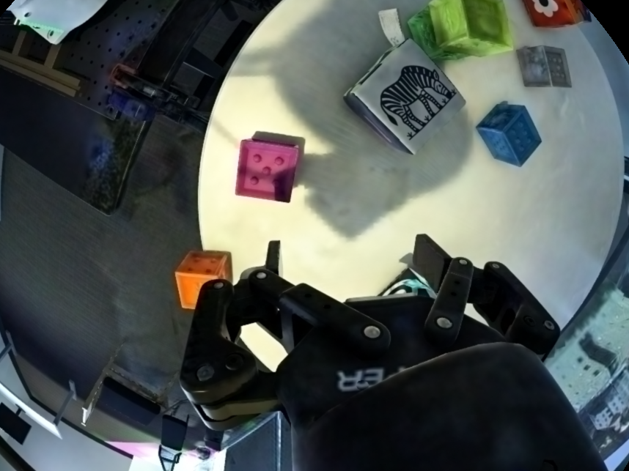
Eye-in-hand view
Give the distance from the end effector fingertips to the magenta building block seen at 269,175. Measure in metres. A rough figure will do.
Answer: That's about 0.11 m.
Check the distance from my fingertips to the grey building block seen at 534,77. Measure in metres. A rough figure will do.
Answer: roughly 0.36 m
Do I correct left or right to get aligned with the dark blue building block seen at 509,139?
Answer: The answer is right.
Q: in the gripper's frame, how should the end effector translate to align with pixel 378,120? Measure in metres. A rough figure will do.
Answer: Needs 0.04 m right and 0.08 m up to point at pixel 378,120.
What move do the gripper fingers need, in their own frame, to reach the yellow-green building block seen at 479,31? Measure in metres. A rough figure will do.
Answer: Looks like 0.12 m right, 0.18 m up and 0.04 m forward.
Tell me the sideways distance I'd have to cover to line up with pixel 511,75. Measure in metres. A rough figure will do.
Answer: It's 0.26 m right.
